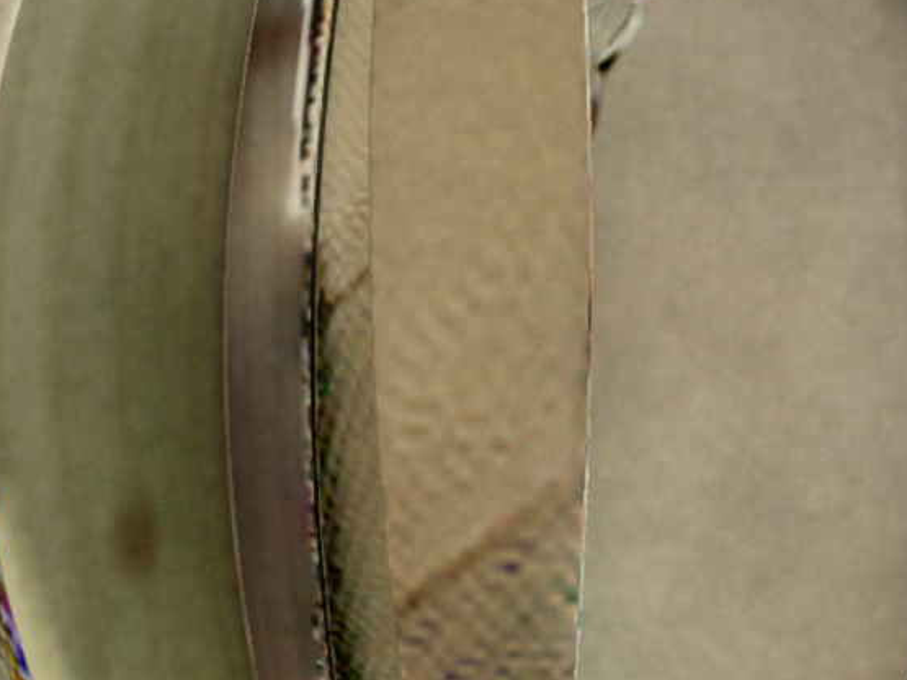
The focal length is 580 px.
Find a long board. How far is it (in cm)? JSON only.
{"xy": [504, 425], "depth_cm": 7.6}
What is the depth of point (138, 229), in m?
0.120
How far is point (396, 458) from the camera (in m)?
0.077
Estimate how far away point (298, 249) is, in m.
0.154
